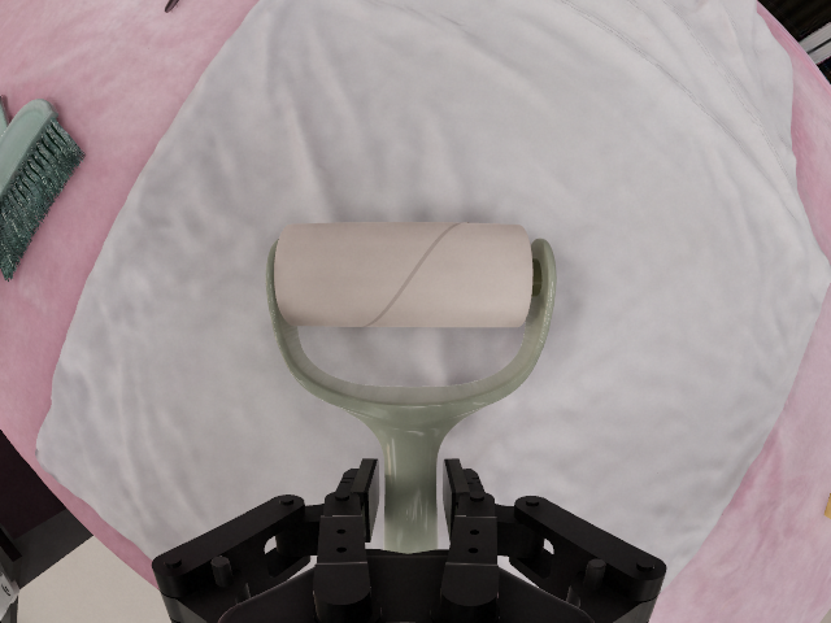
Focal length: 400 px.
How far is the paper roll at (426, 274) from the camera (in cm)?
15.2
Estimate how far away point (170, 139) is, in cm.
19.2
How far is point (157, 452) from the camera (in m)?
0.199
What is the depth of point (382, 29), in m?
0.195
